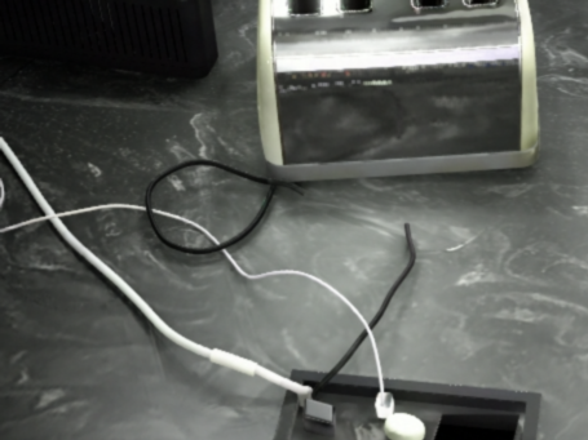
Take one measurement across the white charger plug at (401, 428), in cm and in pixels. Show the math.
Actual span ≈ 3.5 cm
Edge pixels: (385, 425), (425, 433)
Span in the image = √((425 - 385)² + (433 - 425)²) = 41 px
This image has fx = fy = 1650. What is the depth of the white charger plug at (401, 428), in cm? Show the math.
Distance from the camera = focal length × actual span / span in the image = 1650 × 3.5 / 41 = 140.9 cm
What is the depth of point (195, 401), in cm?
146.3
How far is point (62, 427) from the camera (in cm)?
144.5
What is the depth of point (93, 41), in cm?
179.8
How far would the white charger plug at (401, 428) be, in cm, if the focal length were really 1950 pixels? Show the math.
Distance from the camera = focal length × actual span / span in the image = 1950 × 3.5 / 41 = 166.5 cm
